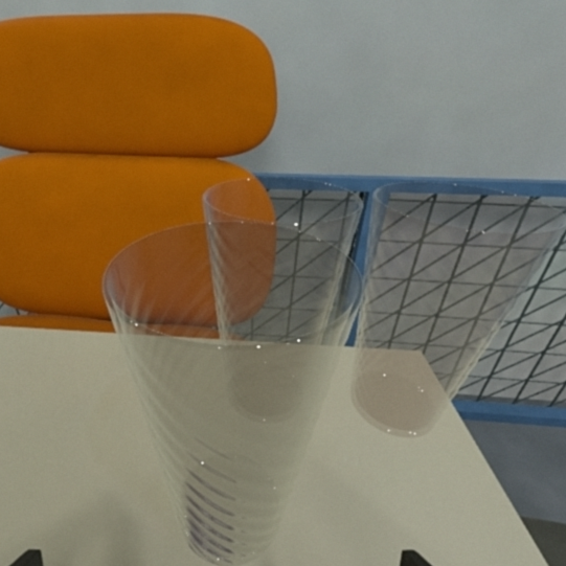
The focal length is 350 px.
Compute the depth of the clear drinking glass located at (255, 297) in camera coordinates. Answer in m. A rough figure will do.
0.16

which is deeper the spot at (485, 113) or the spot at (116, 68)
spot at (485, 113)

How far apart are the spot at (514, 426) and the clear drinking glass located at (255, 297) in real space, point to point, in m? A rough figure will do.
1.36

